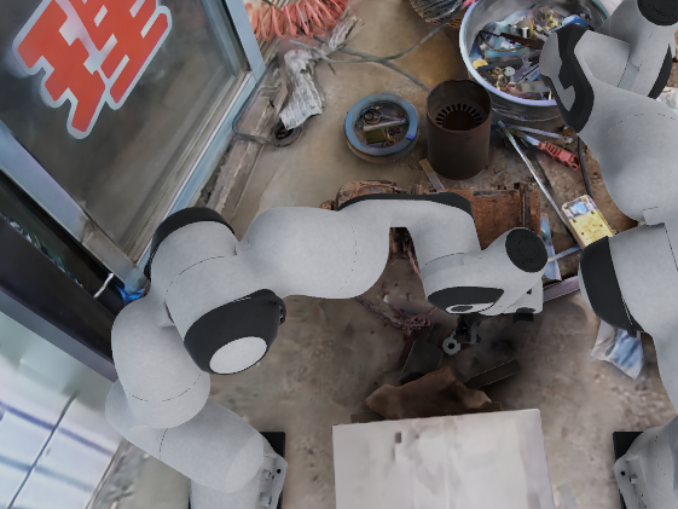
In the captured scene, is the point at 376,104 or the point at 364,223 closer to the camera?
the point at 364,223

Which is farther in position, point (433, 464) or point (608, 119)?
point (433, 464)

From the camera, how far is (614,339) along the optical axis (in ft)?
4.856

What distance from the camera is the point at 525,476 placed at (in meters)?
1.201

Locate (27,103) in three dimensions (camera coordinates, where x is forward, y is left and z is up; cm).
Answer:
(127.9, 50.7, 24.6)

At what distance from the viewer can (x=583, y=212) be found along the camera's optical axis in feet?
5.107

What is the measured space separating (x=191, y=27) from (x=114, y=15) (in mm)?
260

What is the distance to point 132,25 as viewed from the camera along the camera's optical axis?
4.758 feet

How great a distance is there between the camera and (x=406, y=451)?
1.237 meters

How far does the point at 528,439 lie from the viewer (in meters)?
1.222

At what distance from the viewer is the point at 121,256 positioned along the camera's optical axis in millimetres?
1628

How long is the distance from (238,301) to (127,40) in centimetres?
78.3

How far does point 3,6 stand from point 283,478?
91.8 centimetres

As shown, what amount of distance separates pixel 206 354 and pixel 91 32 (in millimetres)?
747

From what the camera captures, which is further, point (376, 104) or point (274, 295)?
point (376, 104)

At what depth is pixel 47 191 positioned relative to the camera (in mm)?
1338

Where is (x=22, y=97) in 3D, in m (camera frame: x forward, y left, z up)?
(1.264, 0.509, 0.253)
